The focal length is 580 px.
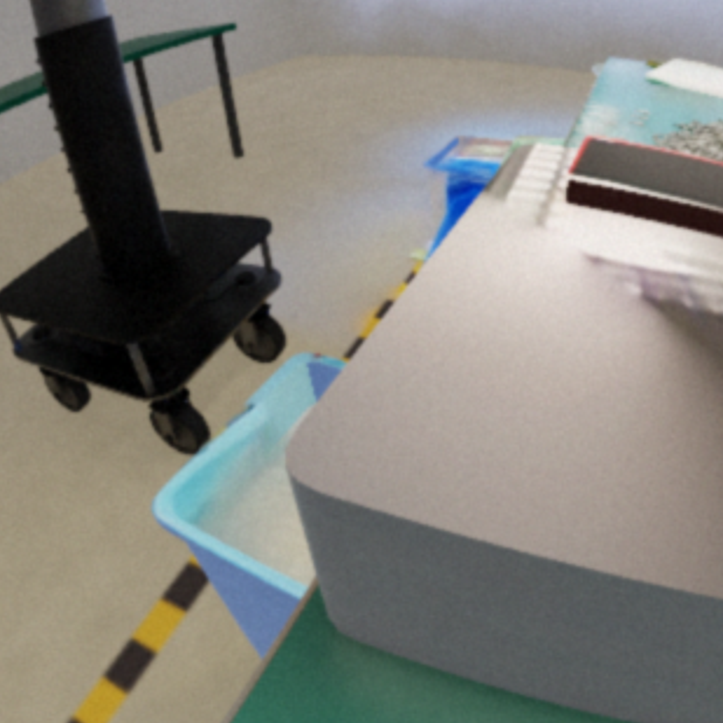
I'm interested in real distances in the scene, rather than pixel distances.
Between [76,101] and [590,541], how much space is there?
1167 mm

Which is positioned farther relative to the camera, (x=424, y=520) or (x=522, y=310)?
(x=522, y=310)

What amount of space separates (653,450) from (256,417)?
20.44 inches

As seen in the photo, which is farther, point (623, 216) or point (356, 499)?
point (623, 216)

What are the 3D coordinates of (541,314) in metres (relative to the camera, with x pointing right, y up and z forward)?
(0.068, 0.018, 0.213)

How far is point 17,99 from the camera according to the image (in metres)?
1.82

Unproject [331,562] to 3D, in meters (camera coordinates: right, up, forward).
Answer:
(-0.010, -0.066, 0.183)

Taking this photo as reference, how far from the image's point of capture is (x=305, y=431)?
17.6 centimetres

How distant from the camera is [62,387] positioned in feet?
4.70

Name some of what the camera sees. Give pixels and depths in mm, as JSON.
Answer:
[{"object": "large grey-brown box", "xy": [668, 555], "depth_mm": 129}]

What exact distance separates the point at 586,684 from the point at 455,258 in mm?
179

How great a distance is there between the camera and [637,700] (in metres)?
0.16

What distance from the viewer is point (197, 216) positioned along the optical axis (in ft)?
4.78

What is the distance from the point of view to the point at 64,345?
129.7cm

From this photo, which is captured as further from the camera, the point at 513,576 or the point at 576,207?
the point at 576,207

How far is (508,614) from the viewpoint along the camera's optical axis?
15.8 centimetres

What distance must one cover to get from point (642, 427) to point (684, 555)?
0.05m

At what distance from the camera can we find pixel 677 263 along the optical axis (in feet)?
0.78
